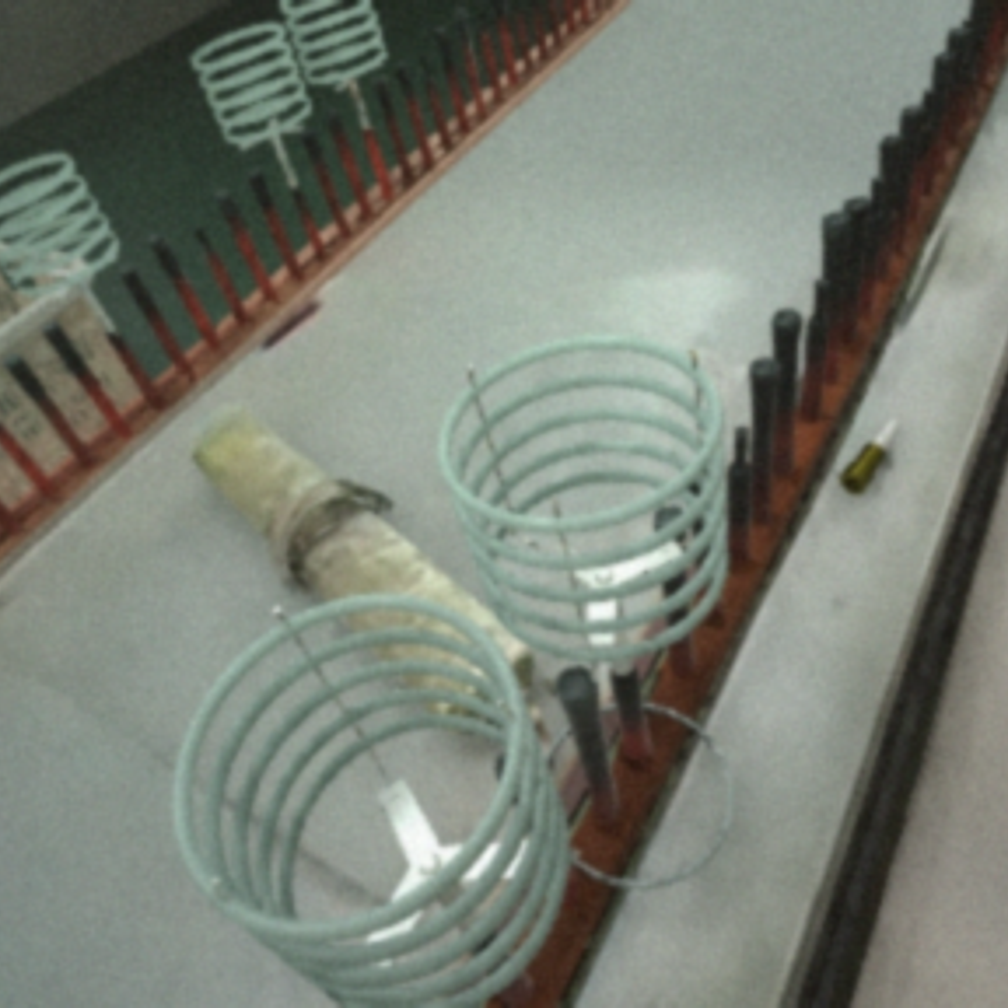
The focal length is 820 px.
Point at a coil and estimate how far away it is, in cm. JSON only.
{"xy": [456, 862], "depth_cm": 20.8}
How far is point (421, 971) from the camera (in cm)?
23.2
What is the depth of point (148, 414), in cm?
93.9
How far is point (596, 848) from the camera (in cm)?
46.6
